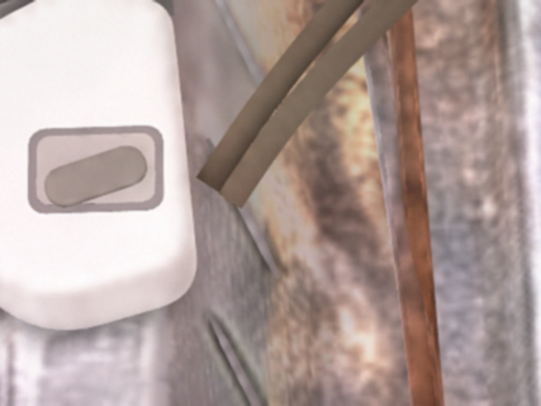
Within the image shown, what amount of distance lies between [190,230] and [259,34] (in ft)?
0.323

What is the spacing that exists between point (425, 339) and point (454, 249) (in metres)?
0.078

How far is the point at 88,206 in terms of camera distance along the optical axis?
55.0 centimetres

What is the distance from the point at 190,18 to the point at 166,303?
82 mm

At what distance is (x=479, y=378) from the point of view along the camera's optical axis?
2.027 ft

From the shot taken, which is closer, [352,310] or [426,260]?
[426,260]

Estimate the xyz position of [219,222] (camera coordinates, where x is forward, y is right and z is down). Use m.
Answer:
(0.601, -0.013, 0.005)

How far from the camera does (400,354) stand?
620mm

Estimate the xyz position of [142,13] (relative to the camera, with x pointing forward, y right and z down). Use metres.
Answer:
(0.569, -0.030, -0.044)

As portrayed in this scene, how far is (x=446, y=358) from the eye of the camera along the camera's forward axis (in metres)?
0.620

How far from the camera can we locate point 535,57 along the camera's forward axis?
25.21 inches

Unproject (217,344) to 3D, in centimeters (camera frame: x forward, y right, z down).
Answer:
(58.8, -1.3, 3.4)

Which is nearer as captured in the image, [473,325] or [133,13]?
[133,13]

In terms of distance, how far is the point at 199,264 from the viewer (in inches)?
23.23

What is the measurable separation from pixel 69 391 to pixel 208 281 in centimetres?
4.7

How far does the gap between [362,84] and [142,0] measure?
0.317ft

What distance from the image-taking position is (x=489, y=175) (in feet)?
2.089

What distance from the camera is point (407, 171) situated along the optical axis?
1.886 feet

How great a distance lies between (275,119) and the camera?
1.838ft

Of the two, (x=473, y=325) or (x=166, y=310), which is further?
(x=473, y=325)

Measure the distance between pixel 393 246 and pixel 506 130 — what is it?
0.079m
